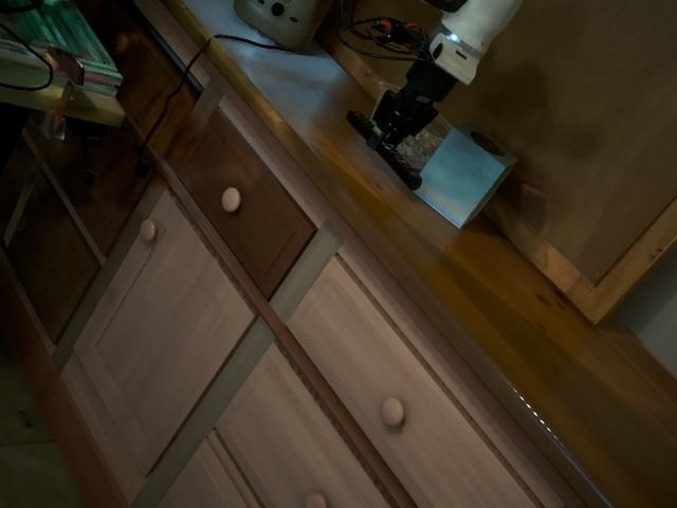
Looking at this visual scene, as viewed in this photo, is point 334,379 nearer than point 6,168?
Yes

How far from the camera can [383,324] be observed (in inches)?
55.63

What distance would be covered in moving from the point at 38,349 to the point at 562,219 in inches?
44.52

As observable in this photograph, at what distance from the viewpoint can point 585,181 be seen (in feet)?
5.256

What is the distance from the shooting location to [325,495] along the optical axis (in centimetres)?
146.0

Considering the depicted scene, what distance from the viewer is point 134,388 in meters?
1.807

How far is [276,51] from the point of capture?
1.809 m

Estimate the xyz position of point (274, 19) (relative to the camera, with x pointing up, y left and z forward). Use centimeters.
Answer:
(44.6, 12.2, 180.3)

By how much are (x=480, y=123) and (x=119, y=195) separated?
2.339ft

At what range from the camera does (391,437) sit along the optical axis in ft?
4.540

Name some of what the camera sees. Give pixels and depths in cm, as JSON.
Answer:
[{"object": "power cord", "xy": [141, 166], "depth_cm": 174.3}, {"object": "blue tissue box", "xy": [487, 162], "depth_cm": 154.7}]

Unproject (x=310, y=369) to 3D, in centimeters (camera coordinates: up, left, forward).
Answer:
(-18.3, 4.4, 149.5)

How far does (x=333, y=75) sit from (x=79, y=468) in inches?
36.83

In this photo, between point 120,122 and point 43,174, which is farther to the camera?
point 43,174

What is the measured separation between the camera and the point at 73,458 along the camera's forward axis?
1913 millimetres

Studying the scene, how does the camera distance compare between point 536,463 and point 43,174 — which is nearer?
point 536,463

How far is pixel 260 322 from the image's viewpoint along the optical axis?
1595 mm

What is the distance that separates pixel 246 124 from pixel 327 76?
0.283 m
